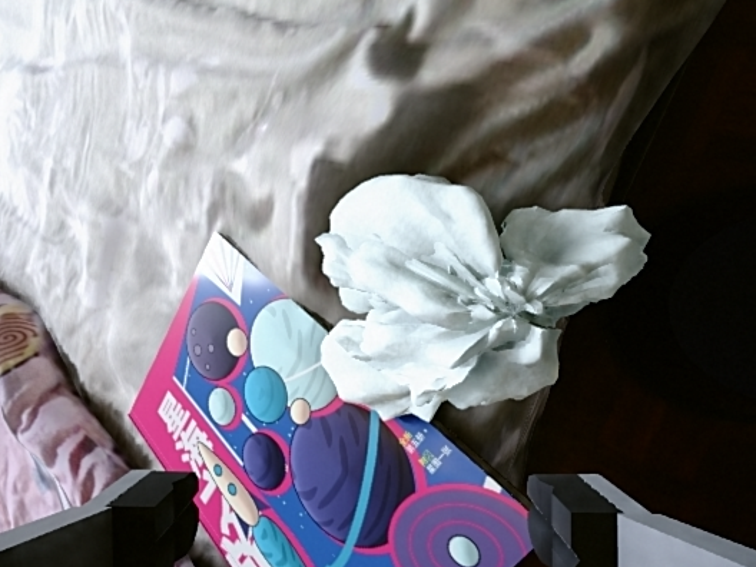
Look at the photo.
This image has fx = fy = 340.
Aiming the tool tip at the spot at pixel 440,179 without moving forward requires 3.0 centimeters to the right and 9.5 centimeters up.
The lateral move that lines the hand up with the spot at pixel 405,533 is 1.8 centimeters to the right.
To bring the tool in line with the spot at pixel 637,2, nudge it right.
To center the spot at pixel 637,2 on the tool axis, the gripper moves 10.5 centimeters to the right and 16.2 centimeters up.
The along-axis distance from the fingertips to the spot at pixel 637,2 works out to 5.2 centimeters.
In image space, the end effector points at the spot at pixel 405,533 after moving down.
